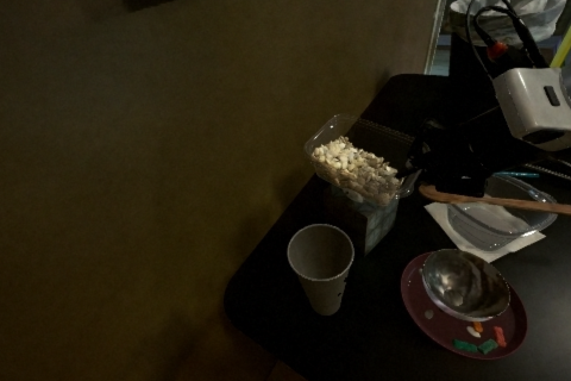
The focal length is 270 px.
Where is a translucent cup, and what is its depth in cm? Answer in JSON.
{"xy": [322, 267], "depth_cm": 50.4}
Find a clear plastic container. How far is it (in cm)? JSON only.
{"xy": [384, 147], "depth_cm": 49.8}
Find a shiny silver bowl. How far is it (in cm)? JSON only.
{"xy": [485, 292], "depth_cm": 46.3}
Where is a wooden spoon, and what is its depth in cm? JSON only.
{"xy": [556, 208], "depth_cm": 47.6}
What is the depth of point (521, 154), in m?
0.289
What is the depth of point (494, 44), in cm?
33.2
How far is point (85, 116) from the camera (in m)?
0.279
